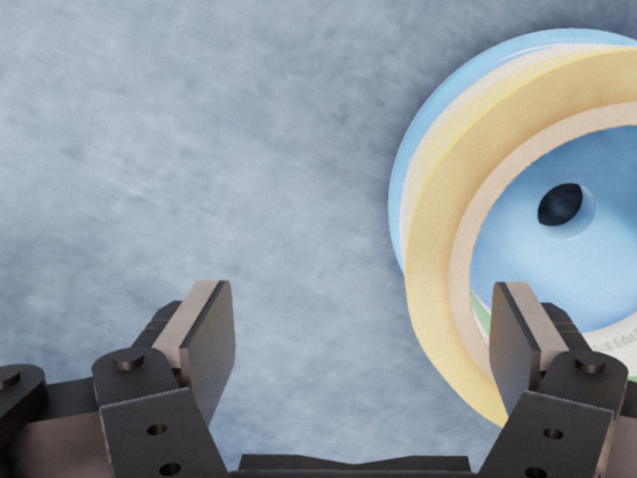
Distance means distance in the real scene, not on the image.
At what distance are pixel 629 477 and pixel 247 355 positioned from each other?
0.167 metres

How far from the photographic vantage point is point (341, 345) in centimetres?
24.8

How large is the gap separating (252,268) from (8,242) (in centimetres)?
8.7

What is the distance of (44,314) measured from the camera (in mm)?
255

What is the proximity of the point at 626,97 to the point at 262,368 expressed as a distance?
0.159m

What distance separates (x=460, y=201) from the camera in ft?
0.545

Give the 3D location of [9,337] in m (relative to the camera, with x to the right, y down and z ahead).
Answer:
(-0.116, 0.037, 0.260)

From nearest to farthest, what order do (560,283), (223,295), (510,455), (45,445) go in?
(510,455)
(45,445)
(223,295)
(560,283)

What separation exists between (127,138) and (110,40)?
1.22 inches

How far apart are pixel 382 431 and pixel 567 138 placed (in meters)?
0.144

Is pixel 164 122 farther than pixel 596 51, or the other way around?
pixel 164 122

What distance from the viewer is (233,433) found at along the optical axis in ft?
0.867

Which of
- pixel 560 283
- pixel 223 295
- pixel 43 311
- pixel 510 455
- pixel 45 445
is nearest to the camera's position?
pixel 510 455

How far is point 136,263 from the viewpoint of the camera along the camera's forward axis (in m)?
0.246

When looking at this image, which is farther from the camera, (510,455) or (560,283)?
(560,283)

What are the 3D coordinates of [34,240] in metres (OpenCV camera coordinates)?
(-0.100, 0.001, 0.247)

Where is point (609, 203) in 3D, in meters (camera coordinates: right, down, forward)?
(0.092, -0.011, 0.209)

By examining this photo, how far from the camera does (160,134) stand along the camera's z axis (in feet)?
0.758

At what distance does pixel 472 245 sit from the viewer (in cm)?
16.9

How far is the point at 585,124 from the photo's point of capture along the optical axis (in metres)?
0.158

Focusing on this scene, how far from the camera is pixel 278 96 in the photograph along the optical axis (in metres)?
0.223

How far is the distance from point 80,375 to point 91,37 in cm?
12.4

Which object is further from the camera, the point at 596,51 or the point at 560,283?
the point at 560,283
